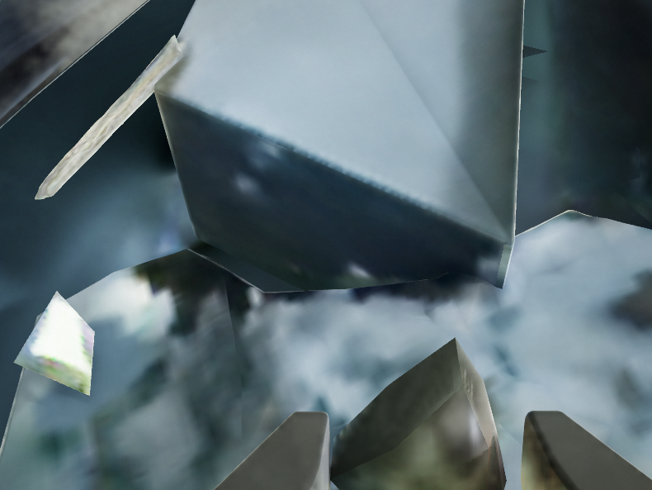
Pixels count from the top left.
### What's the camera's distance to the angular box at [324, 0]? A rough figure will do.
approximately 7in

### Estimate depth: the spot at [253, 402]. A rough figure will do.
approximately 6in

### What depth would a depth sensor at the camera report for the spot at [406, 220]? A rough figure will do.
approximately 6in

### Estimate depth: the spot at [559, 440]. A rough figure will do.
approximately 3in

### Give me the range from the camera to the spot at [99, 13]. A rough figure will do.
approximately 8in

